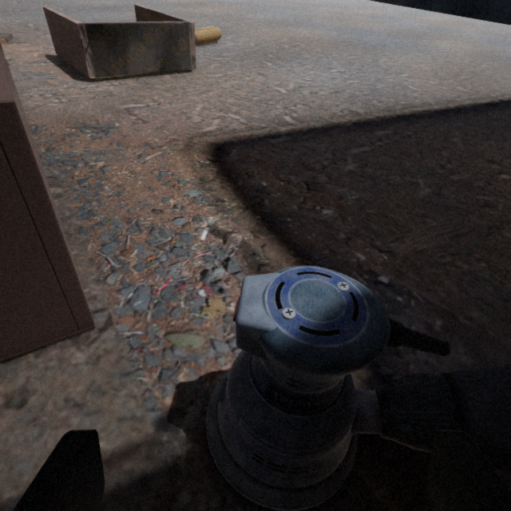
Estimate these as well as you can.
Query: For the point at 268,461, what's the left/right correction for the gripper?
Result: Something like 6 mm right.
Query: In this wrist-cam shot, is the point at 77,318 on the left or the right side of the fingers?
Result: Left, that's it.
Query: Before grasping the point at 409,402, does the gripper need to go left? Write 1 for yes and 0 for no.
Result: 0
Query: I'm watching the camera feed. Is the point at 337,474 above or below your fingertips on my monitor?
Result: The point at 337,474 appears below the fingertips in the image.
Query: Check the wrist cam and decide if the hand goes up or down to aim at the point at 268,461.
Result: I'd say down.
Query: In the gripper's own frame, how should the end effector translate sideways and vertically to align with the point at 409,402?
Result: Shift 105 mm right and 87 mm down.
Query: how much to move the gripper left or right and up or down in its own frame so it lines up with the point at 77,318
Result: It's 168 mm left and 66 mm down.
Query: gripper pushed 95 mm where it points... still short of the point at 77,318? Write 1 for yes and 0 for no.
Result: 1
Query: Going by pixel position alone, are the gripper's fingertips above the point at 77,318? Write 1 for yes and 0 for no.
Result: 0.
